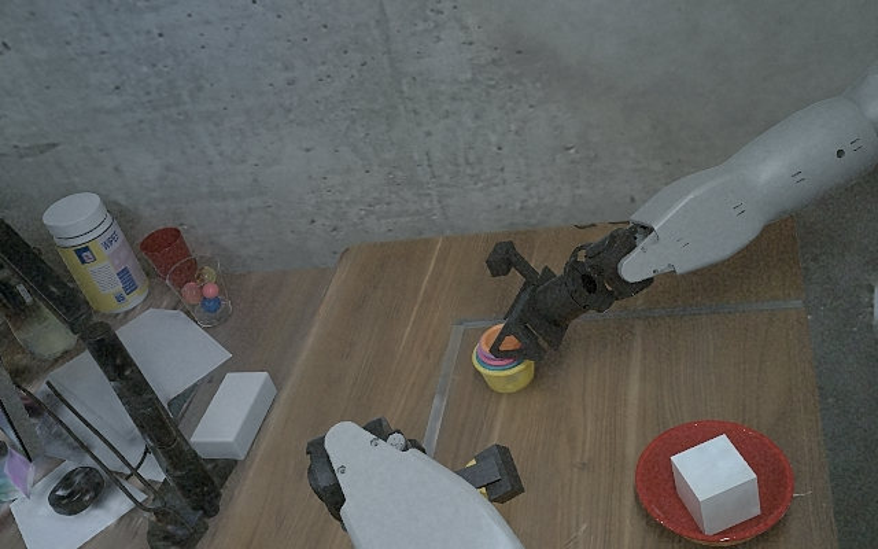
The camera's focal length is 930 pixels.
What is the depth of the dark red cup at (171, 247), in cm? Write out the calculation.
True span ≈ 7.1 cm
Opposite edges: (151, 263), (184, 238)
Apparent span = √((184 − 151)² + (263 − 238)²) = 41 px
Distance from the camera = focal length × true span ÷ apparent span = 930 × 7.1 ÷ 41 = 161.0 cm
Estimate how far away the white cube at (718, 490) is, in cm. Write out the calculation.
True span ≈ 9.2 cm
Opposite edges: (699, 444), (734, 525)
Apparent span = √((734 − 699)² + (525 − 444)²) = 88 px
Distance from the camera = focal length × true span ÷ apparent span = 930 × 9.2 ÷ 88 = 97.2 cm
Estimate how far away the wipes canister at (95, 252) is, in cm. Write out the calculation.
True span ≈ 23.2 cm
Opposite edges: (65, 197), (127, 309)
Apparent span = √((127 − 65)² + (309 − 197)²) = 128 px
Distance from the camera = focal length × true span ÷ apparent span = 930 × 23.2 ÷ 128 = 168.6 cm
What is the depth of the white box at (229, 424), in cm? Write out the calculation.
True span ≈ 14.6 cm
Opposite edges: (213, 458), (256, 372)
Apparent span = √((256 − 213)² + (458 − 372)²) = 96 px
Distance from the camera = focal length × true span ÷ apparent span = 930 × 14.6 ÷ 96 = 141.4 cm
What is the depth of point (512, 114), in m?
1.43
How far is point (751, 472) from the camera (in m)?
0.98
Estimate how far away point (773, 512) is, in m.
0.99
